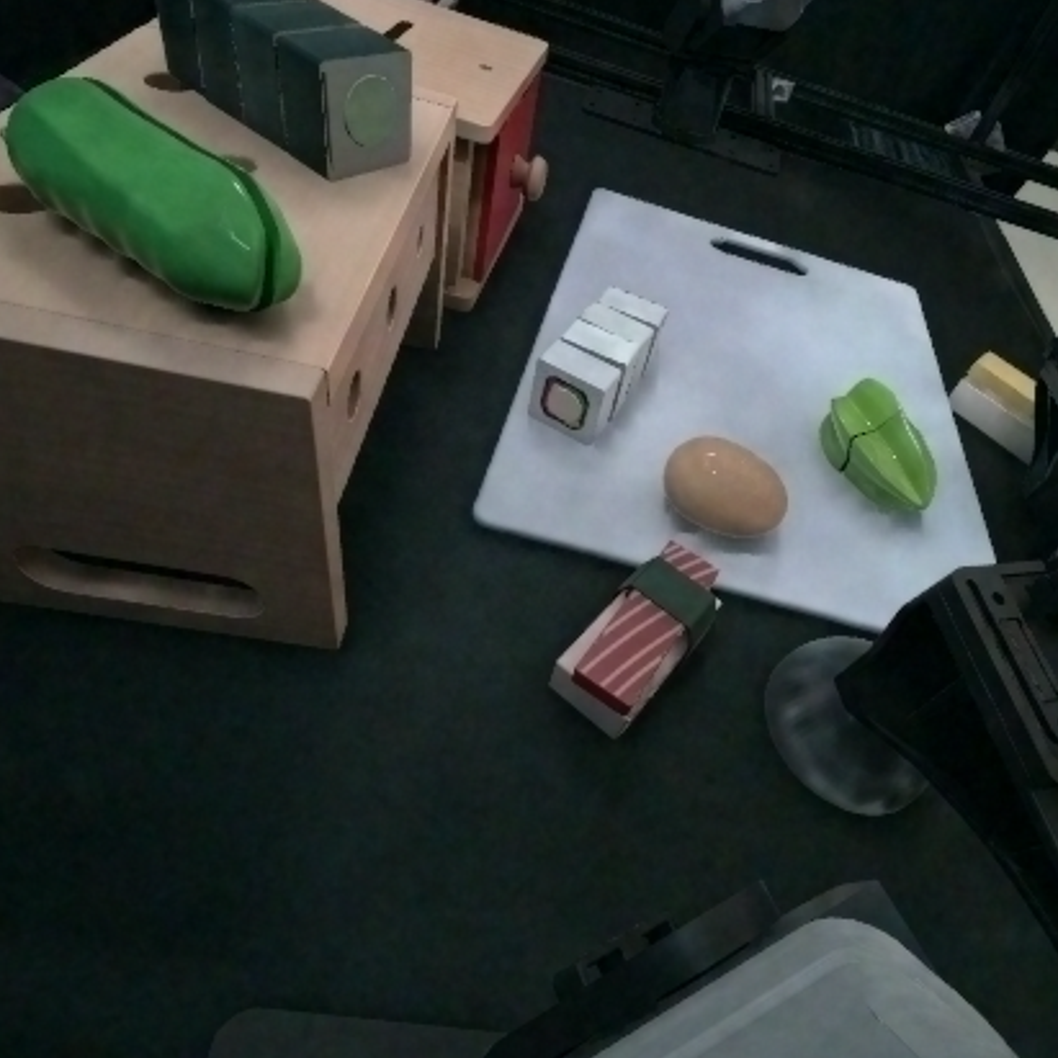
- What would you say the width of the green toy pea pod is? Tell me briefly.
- Somewhere near 3.2 centimeters.
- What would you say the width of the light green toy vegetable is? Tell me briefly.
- Somewhere near 4.5 centimeters.
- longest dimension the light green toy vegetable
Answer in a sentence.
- I'd put the light green toy vegetable at 7.4 centimeters.
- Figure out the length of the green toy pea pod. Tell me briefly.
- Estimated 8.1 centimeters.
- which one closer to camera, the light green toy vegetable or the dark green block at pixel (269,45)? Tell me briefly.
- Going with the dark green block.
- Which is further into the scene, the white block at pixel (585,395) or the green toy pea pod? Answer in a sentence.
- The white block is the farther one.
